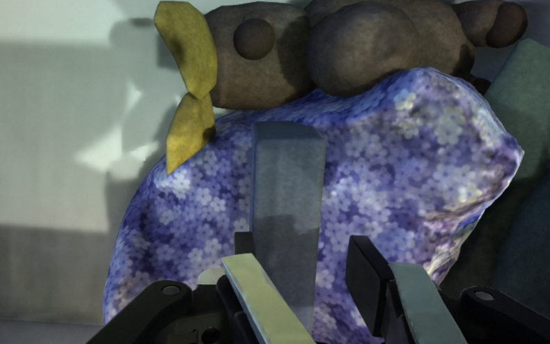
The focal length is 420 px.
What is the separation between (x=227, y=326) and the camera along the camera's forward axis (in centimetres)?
12.1

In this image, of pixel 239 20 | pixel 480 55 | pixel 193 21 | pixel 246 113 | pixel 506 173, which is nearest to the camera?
pixel 506 173

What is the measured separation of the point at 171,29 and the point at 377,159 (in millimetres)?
108

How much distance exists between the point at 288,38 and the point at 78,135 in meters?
0.15

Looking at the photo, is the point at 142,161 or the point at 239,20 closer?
the point at 239,20

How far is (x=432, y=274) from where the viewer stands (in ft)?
0.70

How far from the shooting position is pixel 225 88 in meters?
0.23

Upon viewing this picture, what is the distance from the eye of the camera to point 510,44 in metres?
0.23

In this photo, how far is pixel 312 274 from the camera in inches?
7.38

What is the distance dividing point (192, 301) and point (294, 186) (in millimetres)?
70

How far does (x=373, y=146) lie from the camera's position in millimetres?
190

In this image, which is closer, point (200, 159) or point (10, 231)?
point (200, 159)

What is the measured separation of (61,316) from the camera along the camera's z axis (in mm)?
292

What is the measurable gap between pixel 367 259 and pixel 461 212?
0.181 feet

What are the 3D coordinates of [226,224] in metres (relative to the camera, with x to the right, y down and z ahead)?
(-0.027, 0.030, 0.235)

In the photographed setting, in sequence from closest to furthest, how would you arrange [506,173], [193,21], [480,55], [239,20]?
[506,173], [193,21], [239,20], [480,55]

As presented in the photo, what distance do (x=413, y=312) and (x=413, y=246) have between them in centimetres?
9.6

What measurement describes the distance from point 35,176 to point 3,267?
0.07 metres

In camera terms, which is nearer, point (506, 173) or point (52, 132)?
point (506, 173)

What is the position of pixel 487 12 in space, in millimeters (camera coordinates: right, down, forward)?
(108, -81, 226)

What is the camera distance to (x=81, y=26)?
251mm

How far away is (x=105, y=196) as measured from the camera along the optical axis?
27.8 centimetres

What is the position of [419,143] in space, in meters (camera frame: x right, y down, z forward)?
(0.059, -0.012, 0.179)
